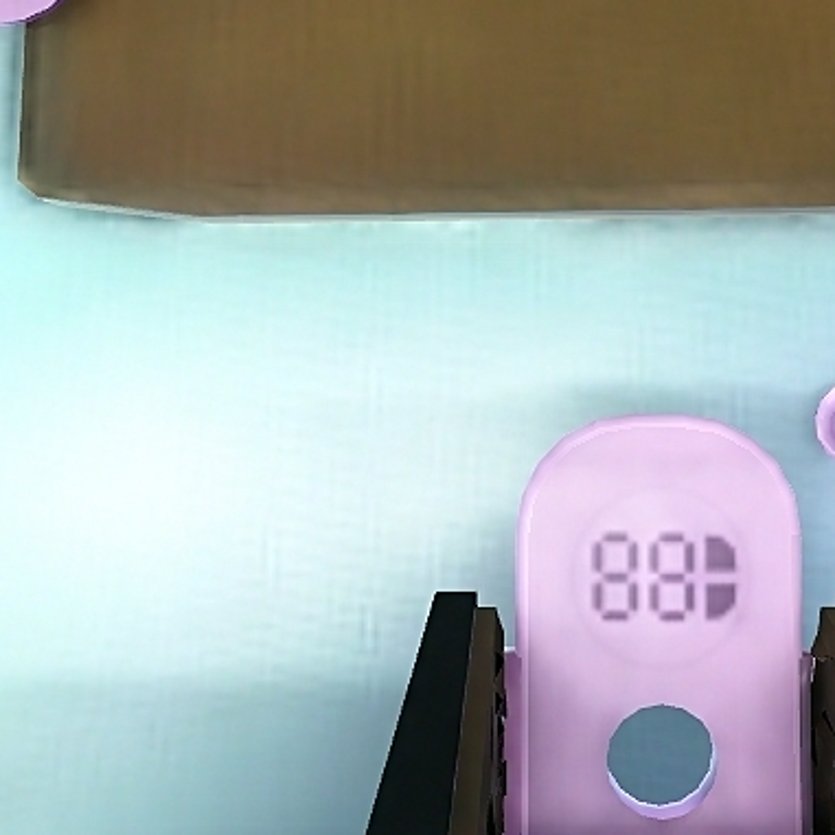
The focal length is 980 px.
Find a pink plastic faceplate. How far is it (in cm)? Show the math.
Location: (656, 612)
Opposite edges: (515, 624), (802, 624)
Span in pixels = 802 - 515 = 287 px
Physical span ≈ 2.8 cm
Distance = focal length * physical span / span in pixels = 980 * 2.8 / 287 = 9.6 cm
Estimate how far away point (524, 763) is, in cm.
9.4
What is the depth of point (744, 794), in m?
0.093
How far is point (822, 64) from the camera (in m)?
0.129
